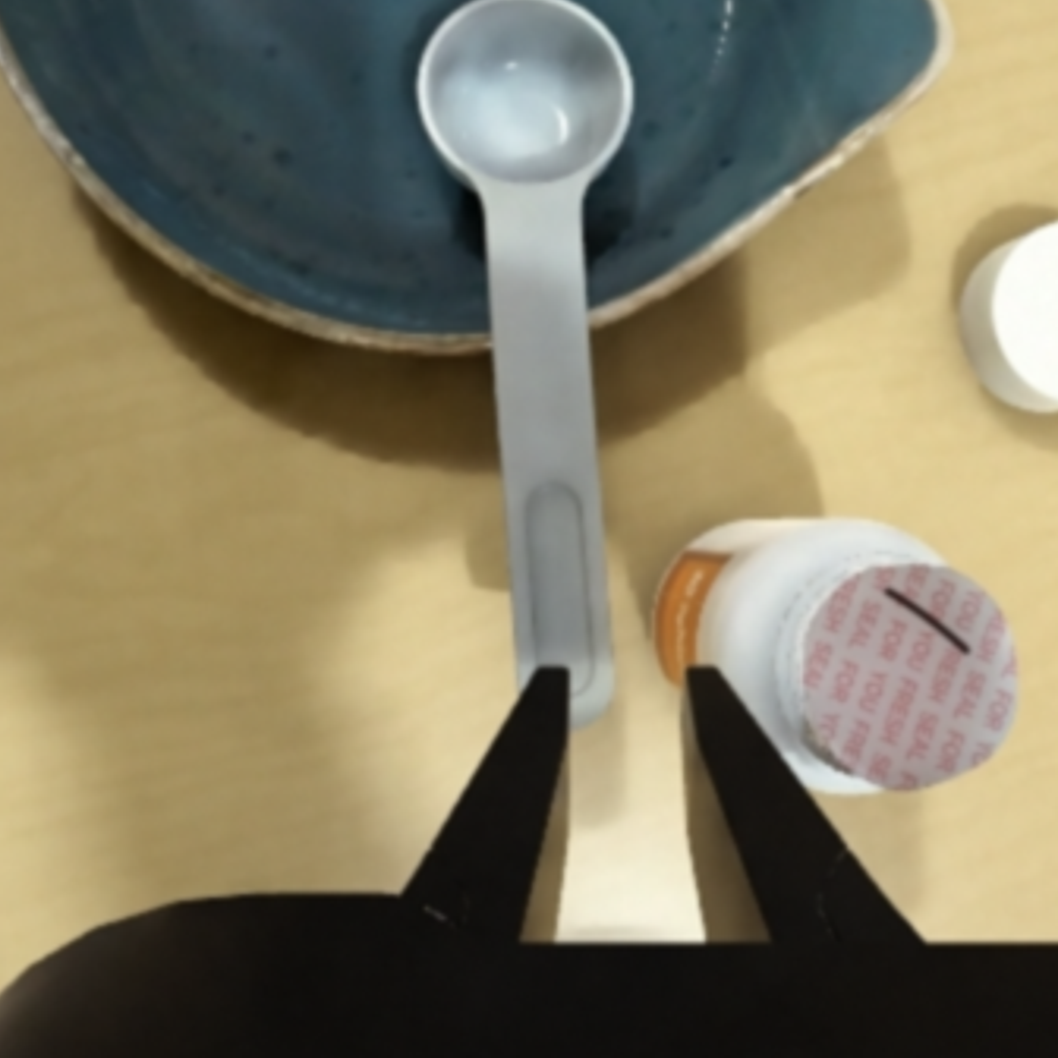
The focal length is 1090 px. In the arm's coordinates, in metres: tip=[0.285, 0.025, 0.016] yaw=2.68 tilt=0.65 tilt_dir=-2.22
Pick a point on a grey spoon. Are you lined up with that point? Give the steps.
Grey spoon: pixel (527, 80)
Spot straight below the gripper: (559, 638)
Error right in the picture ≈ -0.004 m
Error up in the picture ≈ 0.121 m
Picture right, in the arm's axes = (cos(yaw), sin(yaw)) = (cos(2.68), sin(2.68)) = (-0.895, 0.445)
Picture up, in the arm's axes = (-sin(yaw), cos(yaw)) = (-0.445, -0.895)
Move = error right × picture right + error up × picture up = -0.004 × (-0.895, 0.445) + 0.121 × (-0.445, -0.895) = (-0.050, -0.110) m
New position = tip + move = (0.285, 0.025) + (-0.050, -0.110) = (0.235, -0.085) m
Distance to move = √((-0.050)² + (-0.110)²) = 0.121 m
Lined up (within 0.02 m)? 0.121 ≥ 0.02, so no
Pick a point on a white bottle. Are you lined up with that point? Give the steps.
White bottle: pixel (921, 684)
Spot straight below the gripper: (559, 638)
Error right in the picture ≈ 0.053 m
Error up in the picture ≈ -0.004 m
Picture right, in the arm's axes = (cos(yaw), sin(yaw)) = (cos(2.68), sin(2.68)) = (-0.895, 0.445)
Picture up, in the arm's axes = (-sin(yaw), cos(yaw)) = (-0.445, -0.895)
Move = error right × picture right + error up × picture up = 0.053 × (-0.895, 0.445) + (-0.004) × (-0.445, -0.895) = (-0.046, 0.027) m
New position = tip + move = (0.285, 0.025) + (-0.046, 0.027) = (0.239, 0.052) m
Distance to move = √((-0.046)² + 0.027²) = 0.053 m
Lined up (within 0.02 m)? 0.053 ≥ 0.02, so no
